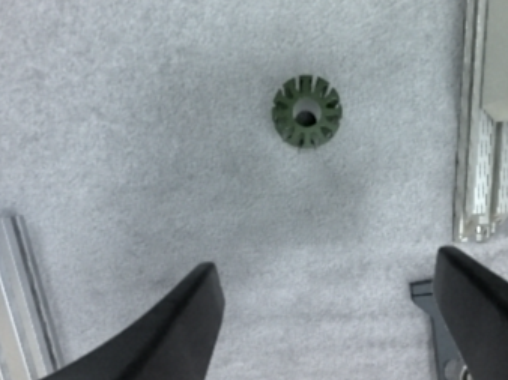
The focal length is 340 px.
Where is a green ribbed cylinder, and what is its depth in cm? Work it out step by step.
Position in the image: (326, 125)
Edge pixels: (307, 75), (307, 152)
Size in the image = 152 − 75 = 77 px
Real size ≈ 4.2 cm
Depth = focal length × real size ÷ size in the image = 340 × 4.2 ÷ 77 = 18.5 cm
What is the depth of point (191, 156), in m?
0.238
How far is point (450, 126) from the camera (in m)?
0.235
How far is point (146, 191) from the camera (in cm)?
24.2
